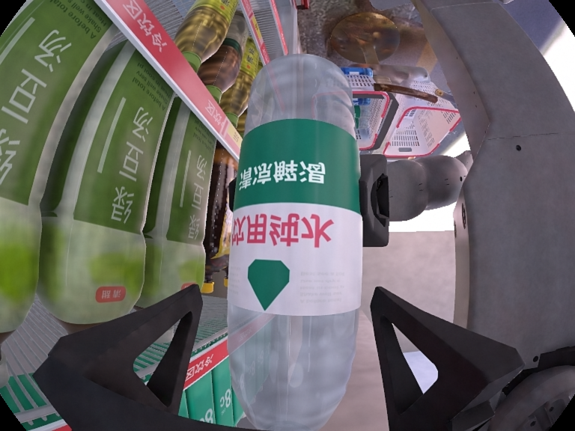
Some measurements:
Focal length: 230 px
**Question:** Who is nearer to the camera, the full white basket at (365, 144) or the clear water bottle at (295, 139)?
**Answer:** The clear water bottle

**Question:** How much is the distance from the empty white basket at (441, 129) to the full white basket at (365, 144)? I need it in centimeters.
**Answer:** About 41.3 centimeters

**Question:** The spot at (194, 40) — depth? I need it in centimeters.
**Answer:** About 20.4 centimeters

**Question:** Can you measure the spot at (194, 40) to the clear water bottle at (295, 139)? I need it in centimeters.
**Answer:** About 23.7 centimeters

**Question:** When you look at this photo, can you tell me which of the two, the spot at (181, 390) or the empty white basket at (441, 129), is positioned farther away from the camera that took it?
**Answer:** The empty white basket at (441, 129)

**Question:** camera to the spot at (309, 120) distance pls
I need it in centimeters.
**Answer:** About 9.1 centimeters

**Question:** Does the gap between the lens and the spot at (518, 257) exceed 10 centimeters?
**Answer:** Yes

